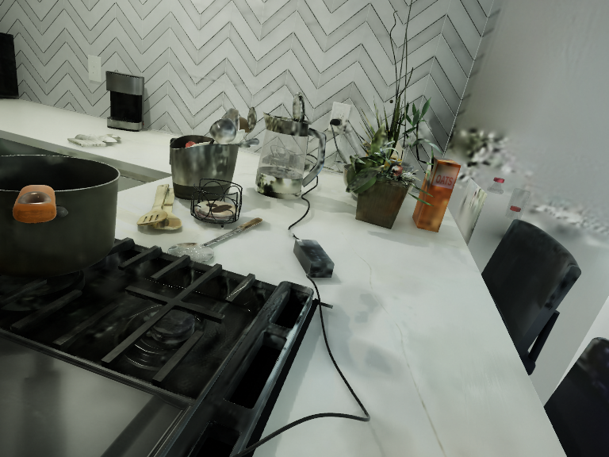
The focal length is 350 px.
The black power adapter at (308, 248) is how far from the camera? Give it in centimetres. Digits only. 72.5
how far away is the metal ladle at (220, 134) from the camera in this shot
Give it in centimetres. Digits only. 84.7
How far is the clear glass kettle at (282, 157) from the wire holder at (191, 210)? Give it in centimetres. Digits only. 35.7
